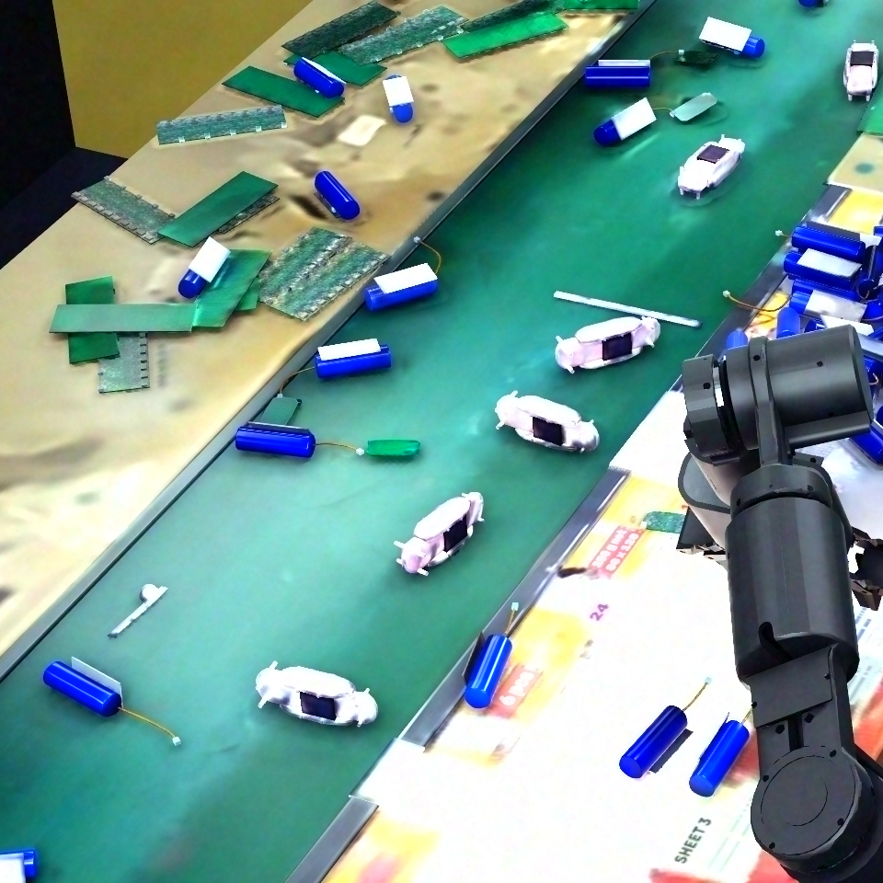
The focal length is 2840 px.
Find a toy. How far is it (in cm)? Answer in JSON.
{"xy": [591, 349], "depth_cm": 241.2}
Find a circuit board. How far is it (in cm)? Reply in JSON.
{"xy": [131, 370], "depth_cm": 244.8}
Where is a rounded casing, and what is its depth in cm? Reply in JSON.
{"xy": [344, 703], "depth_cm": 205.7}
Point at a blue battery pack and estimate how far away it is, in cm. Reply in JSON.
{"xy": [482, 689], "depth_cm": 206.5}
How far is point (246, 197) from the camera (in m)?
2.67
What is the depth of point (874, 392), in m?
2.35
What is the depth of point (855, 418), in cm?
160.0
